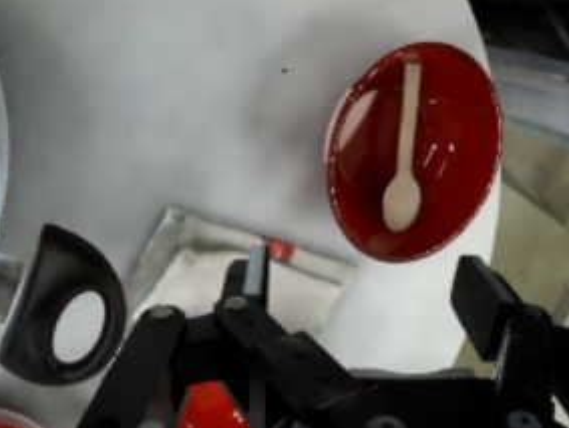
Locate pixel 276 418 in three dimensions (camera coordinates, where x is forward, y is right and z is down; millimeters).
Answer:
(100, -2, 46)

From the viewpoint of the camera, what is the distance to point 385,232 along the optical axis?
1.199 feet

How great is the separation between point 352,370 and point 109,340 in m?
0.144

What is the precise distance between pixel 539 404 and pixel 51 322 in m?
0.195

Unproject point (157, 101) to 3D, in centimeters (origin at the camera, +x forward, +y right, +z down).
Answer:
(28.8, -7.9, -7.2)

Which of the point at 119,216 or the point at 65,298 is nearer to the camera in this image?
the point at 65,298

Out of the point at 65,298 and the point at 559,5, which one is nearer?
the point at 65,298

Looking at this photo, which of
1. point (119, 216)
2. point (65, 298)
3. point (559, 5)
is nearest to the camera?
point (65, 298)

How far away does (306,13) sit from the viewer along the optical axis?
12.13 inches

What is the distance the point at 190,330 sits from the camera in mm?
115

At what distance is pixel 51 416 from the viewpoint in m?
0.326

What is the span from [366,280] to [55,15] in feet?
1.063

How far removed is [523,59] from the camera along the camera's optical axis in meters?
0.730

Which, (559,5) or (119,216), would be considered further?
(559,5)

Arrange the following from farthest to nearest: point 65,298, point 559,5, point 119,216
point 559,5 → point 119,216 → point 65,298

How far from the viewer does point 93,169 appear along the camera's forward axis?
284 millimetres

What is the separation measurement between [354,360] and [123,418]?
40.0 cm

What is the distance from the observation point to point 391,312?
17.61 inches

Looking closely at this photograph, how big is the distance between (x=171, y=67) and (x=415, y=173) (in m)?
0.217

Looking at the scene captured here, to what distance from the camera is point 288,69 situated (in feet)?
1.042

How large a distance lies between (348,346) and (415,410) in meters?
0.366

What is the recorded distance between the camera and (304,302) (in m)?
0.376

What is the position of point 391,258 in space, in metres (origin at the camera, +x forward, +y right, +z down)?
(0.342, 0.078, 0.032)
